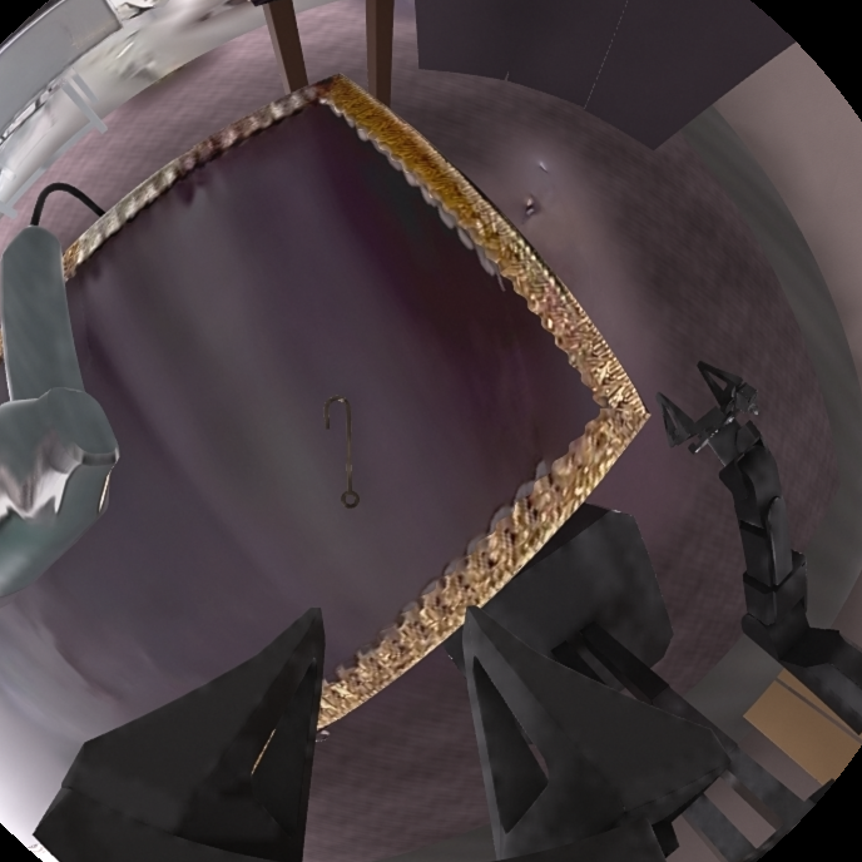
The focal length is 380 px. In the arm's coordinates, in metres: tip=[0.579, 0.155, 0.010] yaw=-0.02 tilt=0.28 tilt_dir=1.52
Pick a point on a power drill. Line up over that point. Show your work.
Power drill: pixel (50, 503)
Spot straight below the gripper: (389, 553)
Gap right in the picture: about -0.142 m
Gap up in the picture: about 0.025 m
Picture right, in the arm's axes = (cos(yaw), sin(yaw)) = (cos(-0.02), sin(-0.02)) = (1.000, -0.020)
Picture up, in the arm's axes = (-sin(yaw), cos(yaw)) = (0.020, 1.000)
Move = gap right * picture right + gap up * picture up = -0.142 * (1.000, -0.020) + 0.025 * (0.020, 1.000) = (-0.141, 0.028) m
Target = tip + move = (0.579, 0.155) + (-0.141, 0.028) = (0.438, 0.183) m
Distance to move = sqrt((-0.141)^2 + 0.028^2) = 0.144 m
Already lined up (within 0.02 m)? 0.144 >= 0.02, so no
